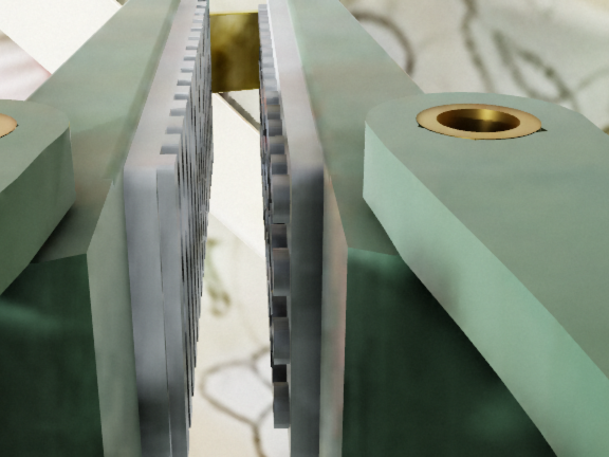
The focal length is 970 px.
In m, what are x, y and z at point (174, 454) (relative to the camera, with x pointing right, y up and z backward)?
(-0.009, -0.015, -0.066)

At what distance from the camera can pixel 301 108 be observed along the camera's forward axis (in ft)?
0.228

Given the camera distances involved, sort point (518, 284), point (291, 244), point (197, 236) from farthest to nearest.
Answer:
point (197, 236)
point (291, 244)
point (518, 284)

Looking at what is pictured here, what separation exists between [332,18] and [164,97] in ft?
0.096

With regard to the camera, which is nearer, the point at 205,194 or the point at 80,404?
the point at 80,404

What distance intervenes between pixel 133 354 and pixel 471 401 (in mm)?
23

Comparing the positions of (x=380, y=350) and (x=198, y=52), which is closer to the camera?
(x=380, y=350)

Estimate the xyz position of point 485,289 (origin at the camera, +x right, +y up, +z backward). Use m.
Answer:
(0.006, -0.002, -0.034)

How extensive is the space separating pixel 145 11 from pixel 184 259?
4.2 cm

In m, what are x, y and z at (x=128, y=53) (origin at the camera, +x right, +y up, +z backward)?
(-0.015, 0.015, -0.081)

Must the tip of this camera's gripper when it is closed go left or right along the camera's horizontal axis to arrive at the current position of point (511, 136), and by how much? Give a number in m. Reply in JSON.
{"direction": "right", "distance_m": 0.018}

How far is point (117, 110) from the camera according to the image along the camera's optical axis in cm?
6.5

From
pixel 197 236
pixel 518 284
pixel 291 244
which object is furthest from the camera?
pixel 197 236

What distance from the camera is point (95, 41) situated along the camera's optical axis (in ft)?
0.281

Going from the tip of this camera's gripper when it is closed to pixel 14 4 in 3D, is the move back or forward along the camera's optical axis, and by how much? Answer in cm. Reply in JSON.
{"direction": "forward", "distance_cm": 1.9}

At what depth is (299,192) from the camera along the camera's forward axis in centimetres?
5.8

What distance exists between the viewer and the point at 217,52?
0.398ft

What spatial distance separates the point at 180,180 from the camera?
6.3cm

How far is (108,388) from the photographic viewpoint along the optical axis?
5.0 cm

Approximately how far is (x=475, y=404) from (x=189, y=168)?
0.034 metres

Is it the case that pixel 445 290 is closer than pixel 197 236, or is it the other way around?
pixel 445 290

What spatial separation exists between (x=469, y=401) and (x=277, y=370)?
0.025 metres

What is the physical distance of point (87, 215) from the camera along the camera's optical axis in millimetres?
48

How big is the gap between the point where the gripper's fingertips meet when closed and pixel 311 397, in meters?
0.065

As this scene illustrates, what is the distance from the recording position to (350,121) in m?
0.063

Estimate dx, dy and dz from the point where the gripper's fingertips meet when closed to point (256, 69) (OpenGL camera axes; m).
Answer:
(0.003, 0.001, -0.002)

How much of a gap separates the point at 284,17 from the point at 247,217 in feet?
0.189
